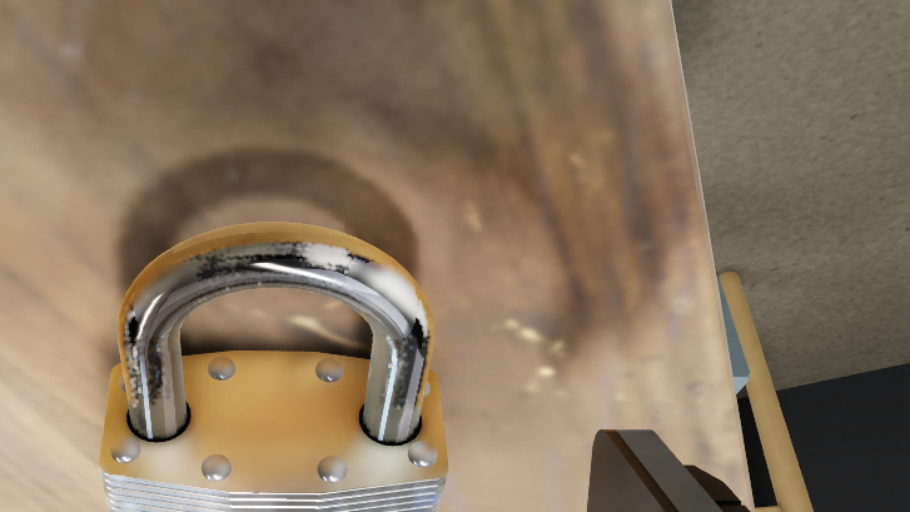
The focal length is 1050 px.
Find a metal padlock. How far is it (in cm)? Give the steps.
Position in the image: (247, 475)
Edges: (105, 415), (443, 415)
Size in the image = 443 - 105 = 338 px
Real size ≈ 4.9 cm
Distance = focal length * real size / size in the image = 1050 * 4.9 / 338 = 15.2 cm
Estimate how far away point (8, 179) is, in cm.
13.3
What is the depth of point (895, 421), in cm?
164.5
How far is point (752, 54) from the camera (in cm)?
120.9
